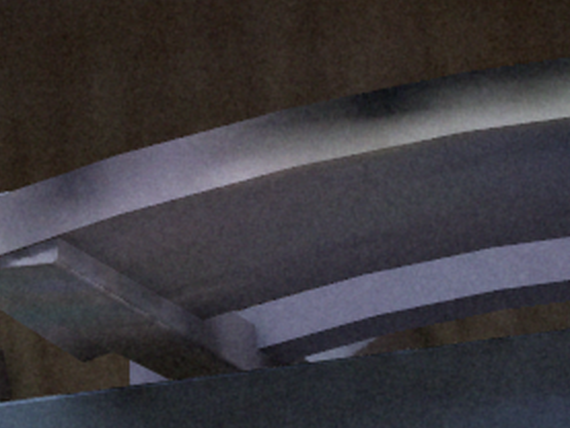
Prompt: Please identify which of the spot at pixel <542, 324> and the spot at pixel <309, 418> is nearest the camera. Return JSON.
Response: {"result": "spot at pixel <309, 418>"}

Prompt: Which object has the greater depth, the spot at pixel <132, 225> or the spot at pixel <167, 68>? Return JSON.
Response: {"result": "spot at pixel <167, 68>"}

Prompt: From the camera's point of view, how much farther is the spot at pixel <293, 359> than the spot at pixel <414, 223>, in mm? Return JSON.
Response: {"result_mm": 208}

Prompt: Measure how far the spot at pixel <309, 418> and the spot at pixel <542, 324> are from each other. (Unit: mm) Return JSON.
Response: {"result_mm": 764}

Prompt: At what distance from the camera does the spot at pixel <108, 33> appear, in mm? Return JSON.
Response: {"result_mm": 1651}

